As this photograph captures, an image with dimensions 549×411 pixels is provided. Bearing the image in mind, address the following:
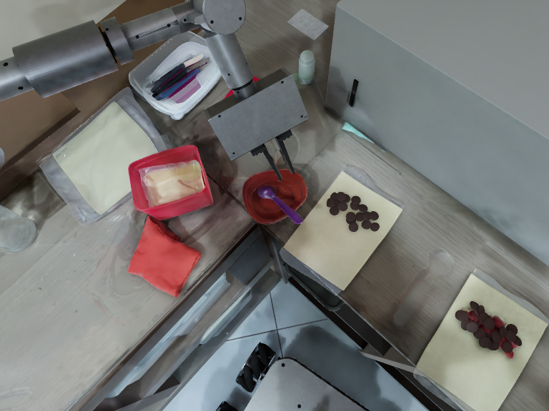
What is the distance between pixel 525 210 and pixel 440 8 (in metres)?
0.400

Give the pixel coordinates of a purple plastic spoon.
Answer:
[264,194]

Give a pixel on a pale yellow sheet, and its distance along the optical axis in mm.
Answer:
[322,261], 822 mm

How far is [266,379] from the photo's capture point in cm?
131.1

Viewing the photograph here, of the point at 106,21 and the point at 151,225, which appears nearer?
the point at 106,21

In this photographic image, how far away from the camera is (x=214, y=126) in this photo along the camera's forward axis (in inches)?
23.01

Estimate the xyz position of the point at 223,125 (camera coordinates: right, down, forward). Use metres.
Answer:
(-0.080, -0.125, 0.588)

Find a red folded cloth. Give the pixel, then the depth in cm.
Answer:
(158, 255), 81.9 cm

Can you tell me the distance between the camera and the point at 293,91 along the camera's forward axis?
592 millimetres

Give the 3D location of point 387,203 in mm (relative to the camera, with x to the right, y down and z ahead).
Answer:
(257, -4, 855)

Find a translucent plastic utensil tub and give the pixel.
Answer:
(152, 64)

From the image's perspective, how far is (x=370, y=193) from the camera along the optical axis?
86.6cm

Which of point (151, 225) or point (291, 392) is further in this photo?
point (291, 392)

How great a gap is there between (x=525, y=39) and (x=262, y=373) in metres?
1.291

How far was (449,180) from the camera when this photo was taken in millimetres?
806

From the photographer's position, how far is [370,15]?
2.121 ft

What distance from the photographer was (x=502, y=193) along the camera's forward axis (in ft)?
2.340

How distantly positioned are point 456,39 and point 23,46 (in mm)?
620

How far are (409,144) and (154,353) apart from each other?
832 millimetres

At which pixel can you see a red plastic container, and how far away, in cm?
(188,152), 83.4 cm

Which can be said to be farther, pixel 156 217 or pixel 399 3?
pixel 156 217

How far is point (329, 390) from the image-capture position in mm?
1287
